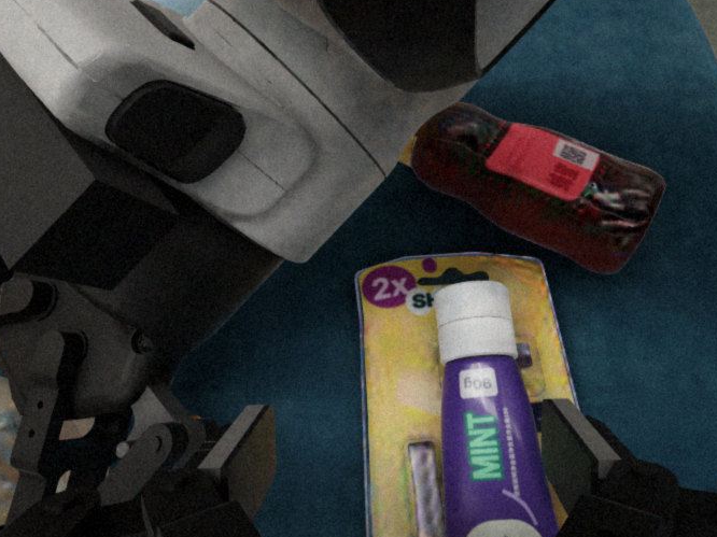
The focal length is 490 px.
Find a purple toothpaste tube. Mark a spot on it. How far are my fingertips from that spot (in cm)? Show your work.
Where the fingertips would meet: pixel (408, 428), depth ≈ 14.6 cm
Purple toothpaste tube: pixel (477, 367), depth ≈ 19.1 cm
Forward = object depth - fingertip depth = 19.1 - 14.6 = 4.5 cm
Right of the fingertips ≈ 2.8 cm
Down from the fingertips ≈ -0.7 cm
Distance = sqrt(forward^2 + right^2 + down^2) = sqrt(4.5^2 + 2.8^2 + (-0.7)^2) = 5.3 cm
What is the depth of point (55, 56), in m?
0.10
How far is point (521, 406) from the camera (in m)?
0.19
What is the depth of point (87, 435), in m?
0.18
